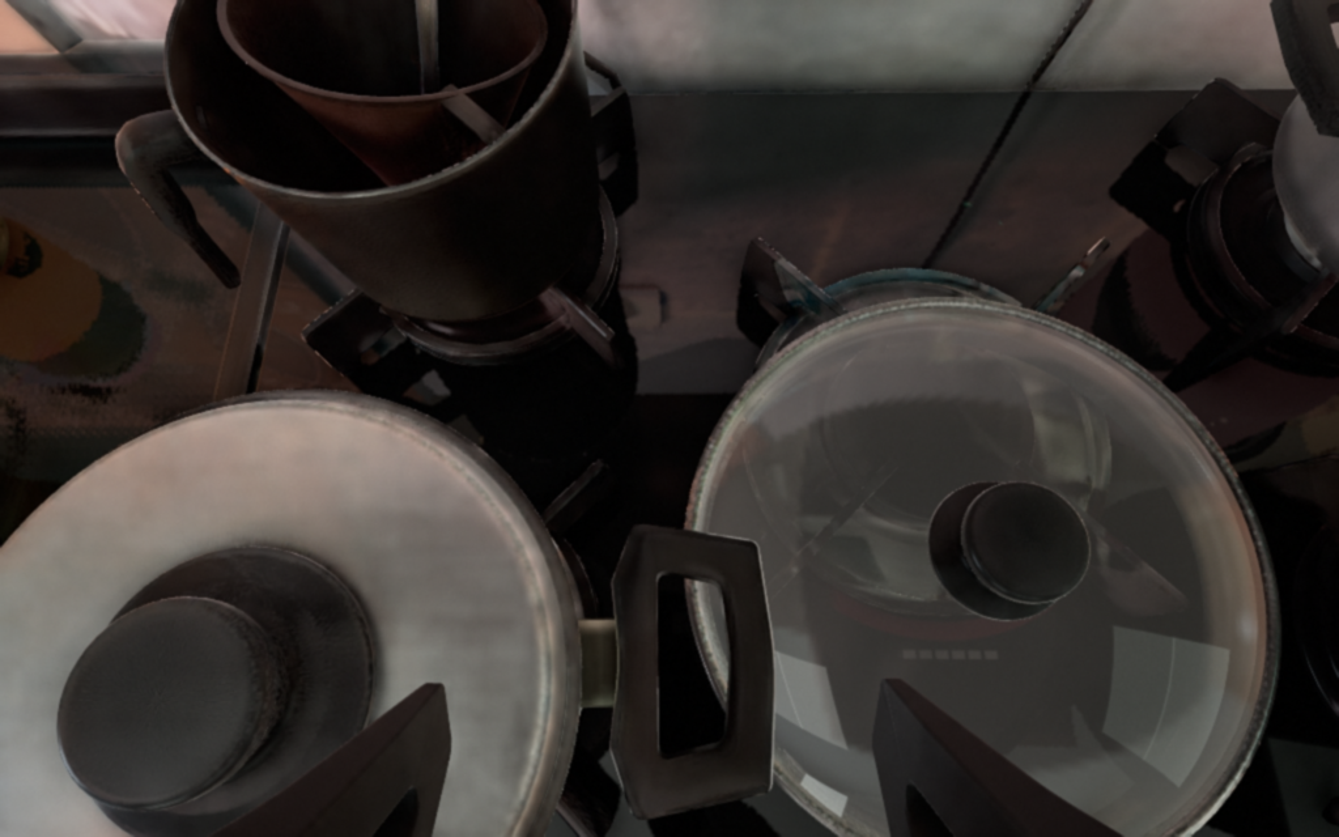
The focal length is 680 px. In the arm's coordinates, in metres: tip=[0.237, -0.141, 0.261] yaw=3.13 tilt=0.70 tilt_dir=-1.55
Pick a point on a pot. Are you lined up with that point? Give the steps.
Pot: at (710, 767)
Going straight down, the gripper lands at: (675, 665)
Error right in the picture ≈ 0.011 m
Error up in the picture ≈ -0.022 m
Picture right, in the arm's axes = (cos(yaw), sin(yaw)) = (cos(3.13), sin(3.13)) = (-1.000, 0.012)
Picture up, in the arm's axes = (-sin(yaw), cos(yaw)) = (-0.012, -1.000)
Move = error right × picture right + error up × picture up = 0.011 × (-1.000, 0.012) + (-0.022) × (-0.012, -1.000) = (-0.011, 0.022) m
Goal = tip + move = (0.237, -0.141) + (-0.011, 0.022) = (0.226, -0.119) m
Distance to move = √((-0.011)² + 0.022²) = 0.025 m
Lined up (within 0.02 m)? 0.025 ≥ 0.02, so no
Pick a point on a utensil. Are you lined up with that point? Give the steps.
Utensil: at (430, 85)
Going straight down, the gripper lands at: (675, 665)
Error right in the picture ≈ -0.109 m
Error up in the picture ≈ 0.244 m
Picture right, in the arm's axes = (cos(yaw), sin(yaw)) = (cos(3.13), sin(3.13)) = (-1.000, 0.012)
Picture up, in the arm's axes = (-sin(yaw), cos(yaw)) = (-0.012, -1.000)
Move = error right × picture right + error up × picture up = -0.109 × (-1.000, 0.012) + 0.244 × (-0.012, -1.000) = (0.106, -0.245) m
Goal = tip + move = (0.237, -0.141) + (0.106, -0.245) = (0.343, -0.386) m
Distance to move = √(0.106² + (-0.245)²) = 0.267 m
Lined up (within 0.02 m)? 0.267 ≥ 0.02, so no
